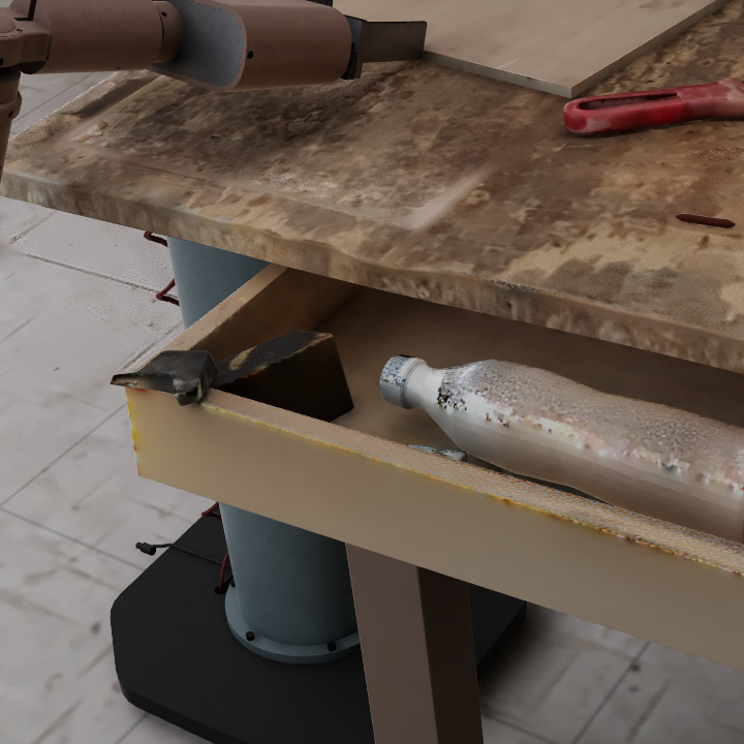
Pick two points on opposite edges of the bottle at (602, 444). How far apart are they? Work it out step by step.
Real span ~ 5.2 cm
Edges: (588, 493), (617, 395)
Span in pixels = sqrt((617 - 588)**2 + (493 - 395)**2) = 102 px
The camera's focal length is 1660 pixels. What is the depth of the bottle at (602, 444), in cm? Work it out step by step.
Distance = focal length * real span / span in pixels = 1660 * 5.2 / 102 = 84.6 cm
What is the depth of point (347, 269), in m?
0.944
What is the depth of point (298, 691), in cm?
184.5
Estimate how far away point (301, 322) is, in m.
1.035
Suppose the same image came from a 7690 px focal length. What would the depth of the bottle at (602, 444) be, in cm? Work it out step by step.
Distance = focal length * real span / span in pixels = 7690 * 5.2 / 102 = 392.0 cm
